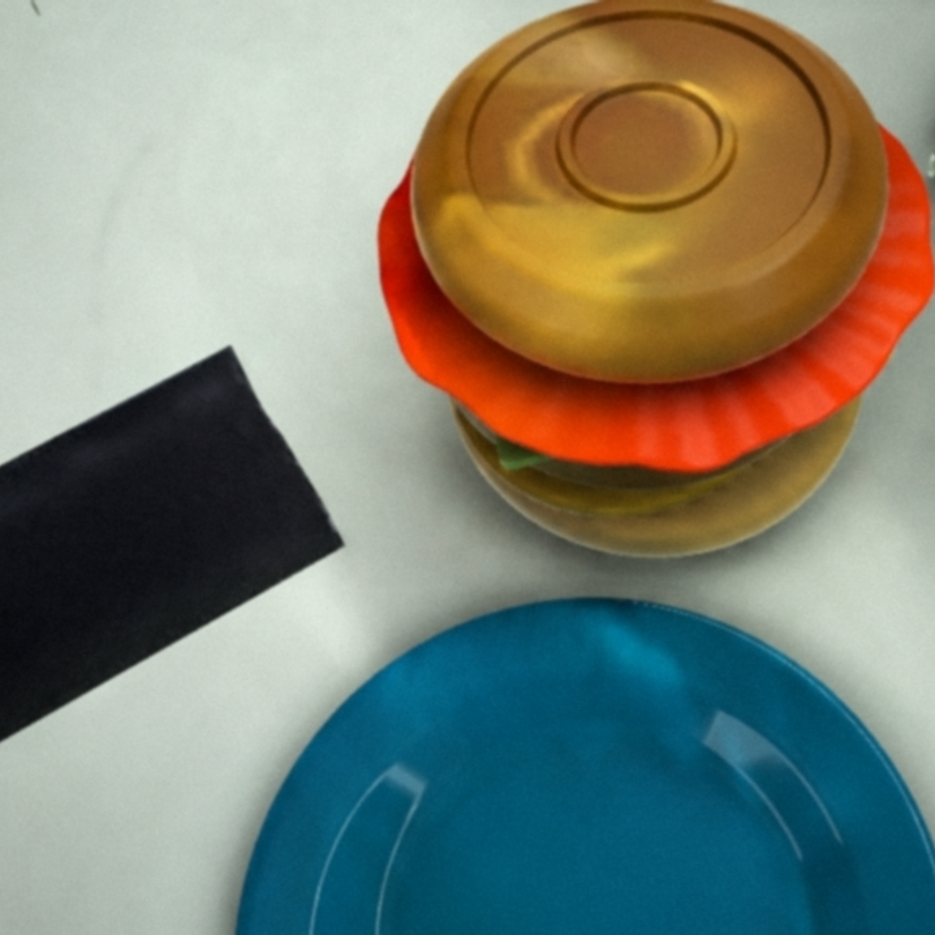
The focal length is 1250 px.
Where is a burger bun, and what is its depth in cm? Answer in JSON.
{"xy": [609, 132], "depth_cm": 16.9}
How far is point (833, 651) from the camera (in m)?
0.199
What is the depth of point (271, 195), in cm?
25.7
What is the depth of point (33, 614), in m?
0.214
